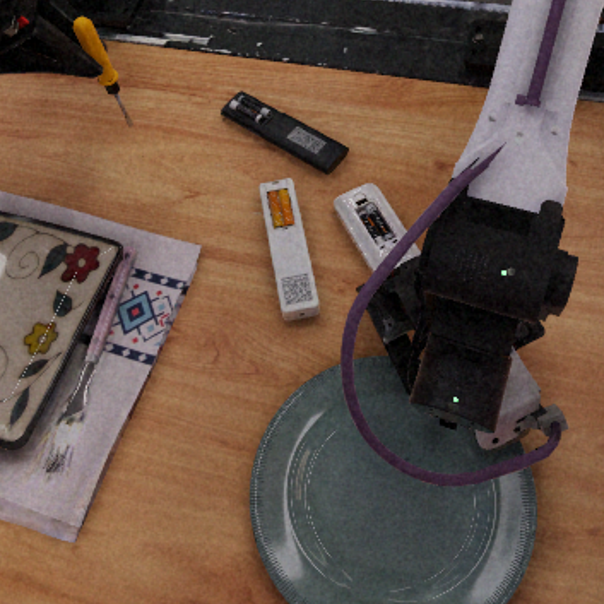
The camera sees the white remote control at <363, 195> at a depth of 735 millimetres.
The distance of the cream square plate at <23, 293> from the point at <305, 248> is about 281 millimetres.
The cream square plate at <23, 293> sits 737 millimetres from the camera.
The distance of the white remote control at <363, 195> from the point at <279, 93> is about 190 millimetres.
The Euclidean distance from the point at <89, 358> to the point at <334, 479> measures 249 millimetres.
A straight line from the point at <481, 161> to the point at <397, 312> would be 220 millimetres long.
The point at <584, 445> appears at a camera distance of 632 millimetres.
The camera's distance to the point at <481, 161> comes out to 410 millimetres.
